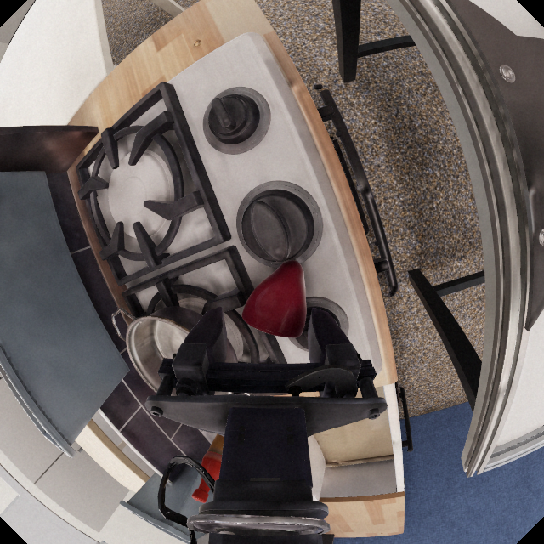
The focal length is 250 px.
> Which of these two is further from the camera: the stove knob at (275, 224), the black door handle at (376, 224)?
The black door handle.
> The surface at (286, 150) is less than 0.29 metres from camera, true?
Yep.
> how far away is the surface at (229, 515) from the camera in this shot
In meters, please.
About 0.04 metres.
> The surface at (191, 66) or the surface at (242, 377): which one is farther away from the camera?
The surface at (191, 66).
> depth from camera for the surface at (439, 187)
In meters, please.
About 0.56 metres.
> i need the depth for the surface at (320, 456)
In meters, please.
About 0.40 metres.
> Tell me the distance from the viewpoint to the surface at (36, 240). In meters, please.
About 0.15 metres.
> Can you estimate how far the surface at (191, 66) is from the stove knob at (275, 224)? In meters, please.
About 0.14 metres.
